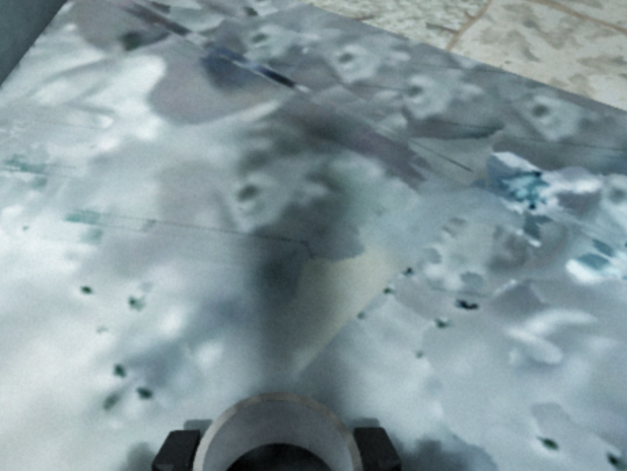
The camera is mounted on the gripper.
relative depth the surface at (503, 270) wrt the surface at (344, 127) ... -45 mm.
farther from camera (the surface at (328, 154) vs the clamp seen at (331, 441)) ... The surface at (328, 154).
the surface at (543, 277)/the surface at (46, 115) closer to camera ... The surface at (543, 277).
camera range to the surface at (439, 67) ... 282 mm.
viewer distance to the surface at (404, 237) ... 216 mm.
